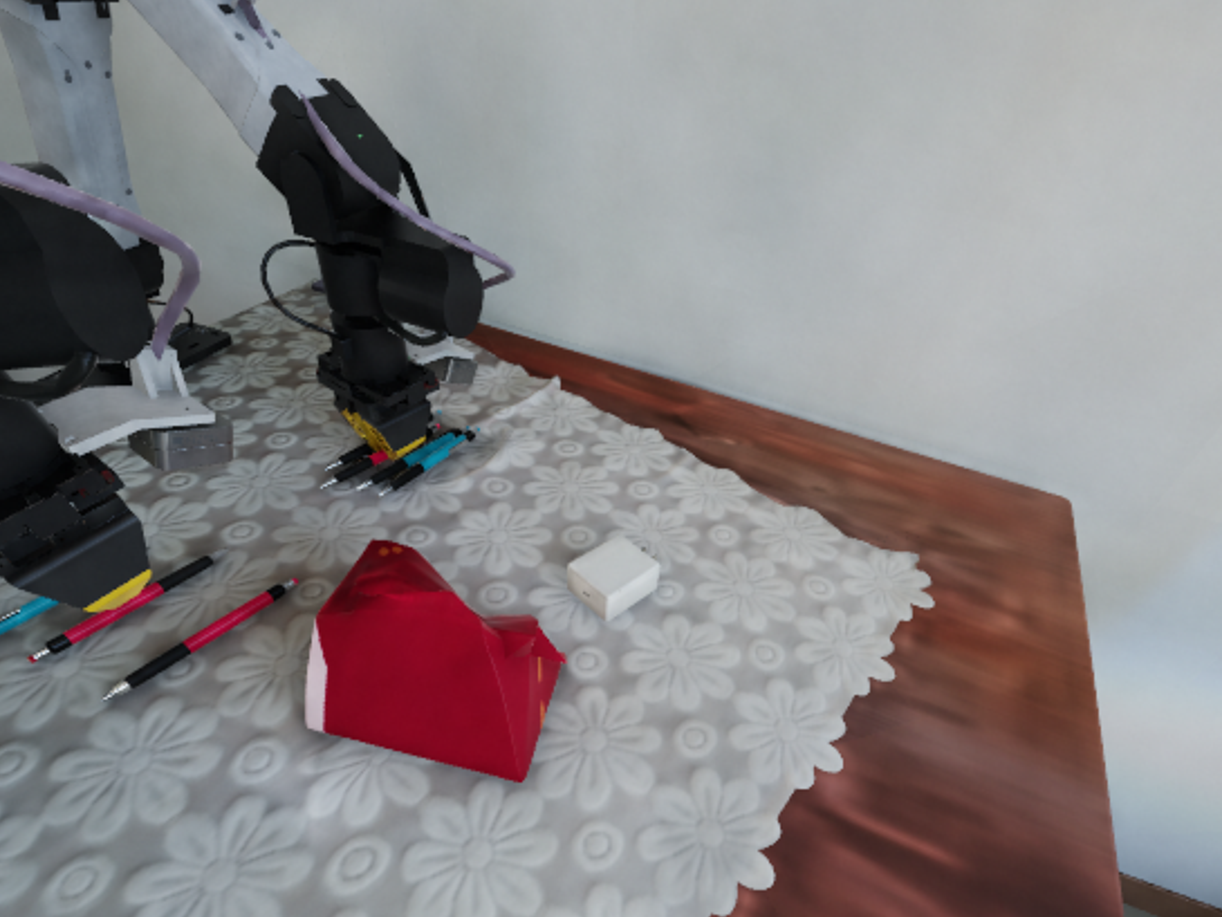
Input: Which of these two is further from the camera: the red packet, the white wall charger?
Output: It would be the white wall charger.
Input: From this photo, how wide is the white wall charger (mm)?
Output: roughly 66 mm
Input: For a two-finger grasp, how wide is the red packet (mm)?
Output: About 111 mm.
